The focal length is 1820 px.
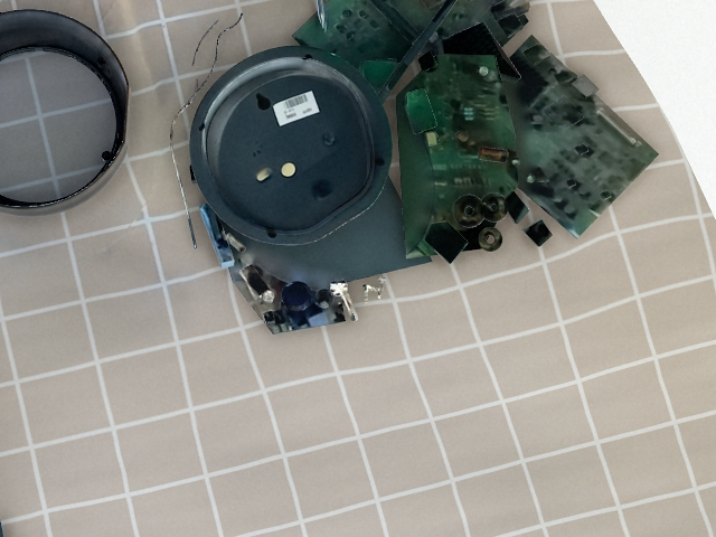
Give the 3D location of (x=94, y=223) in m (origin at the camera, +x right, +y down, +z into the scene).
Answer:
(-0.175, -0.030, 1.208)

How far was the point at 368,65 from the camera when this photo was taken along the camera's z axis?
1220mm

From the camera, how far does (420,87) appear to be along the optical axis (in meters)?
1.200

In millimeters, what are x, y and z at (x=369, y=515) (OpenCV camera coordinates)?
(8, 159, 1173)

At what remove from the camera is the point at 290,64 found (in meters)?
1.199

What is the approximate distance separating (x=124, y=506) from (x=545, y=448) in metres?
0.274

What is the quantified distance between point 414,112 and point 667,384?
24.4 centimetres

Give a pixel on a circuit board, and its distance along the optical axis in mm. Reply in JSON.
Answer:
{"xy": [437, 163], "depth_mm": 1204}

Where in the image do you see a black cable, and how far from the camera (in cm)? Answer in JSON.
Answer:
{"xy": [410, 58], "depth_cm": 120.9}

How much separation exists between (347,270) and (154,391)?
14.9 cm

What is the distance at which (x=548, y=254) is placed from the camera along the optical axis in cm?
121.5

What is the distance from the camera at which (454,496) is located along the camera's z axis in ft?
3.863

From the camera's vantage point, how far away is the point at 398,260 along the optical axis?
3.960 feet

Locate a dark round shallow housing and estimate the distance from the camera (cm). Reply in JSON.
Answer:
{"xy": [283, 157], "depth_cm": 119.7}

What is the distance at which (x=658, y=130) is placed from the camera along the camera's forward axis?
123.7 centimetres

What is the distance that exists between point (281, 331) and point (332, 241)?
7.0 centimetres

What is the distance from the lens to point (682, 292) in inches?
47.76
